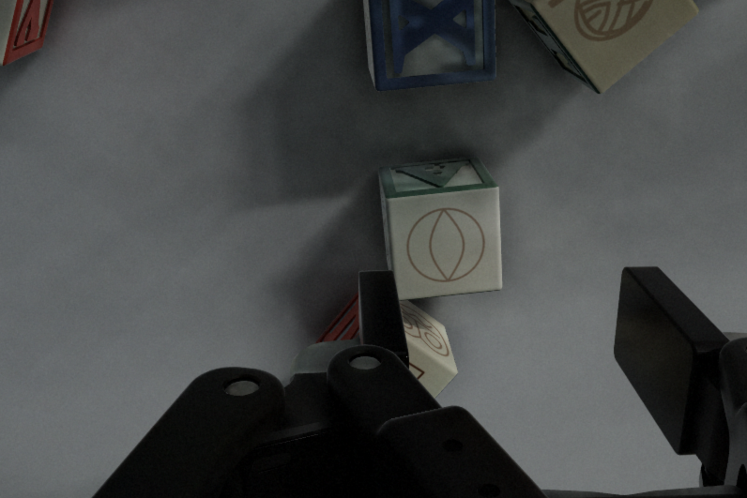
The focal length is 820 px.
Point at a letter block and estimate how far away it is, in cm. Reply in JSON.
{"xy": [443, 36], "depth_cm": 19.7}
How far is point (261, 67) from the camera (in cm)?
22.8
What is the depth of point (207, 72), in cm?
22.8
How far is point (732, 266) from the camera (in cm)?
26.0
